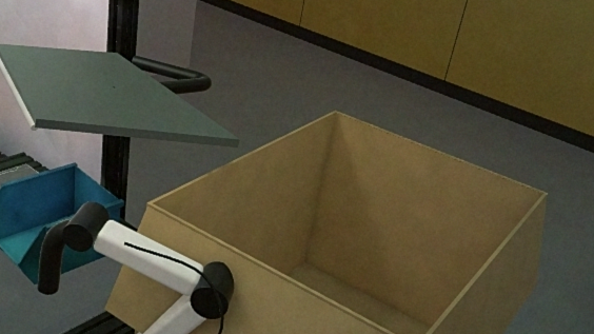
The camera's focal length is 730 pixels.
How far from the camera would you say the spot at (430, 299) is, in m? about 1.39 metres
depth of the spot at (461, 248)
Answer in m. about 1.32 metres
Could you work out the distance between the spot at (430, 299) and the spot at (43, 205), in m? about 0.75 metres
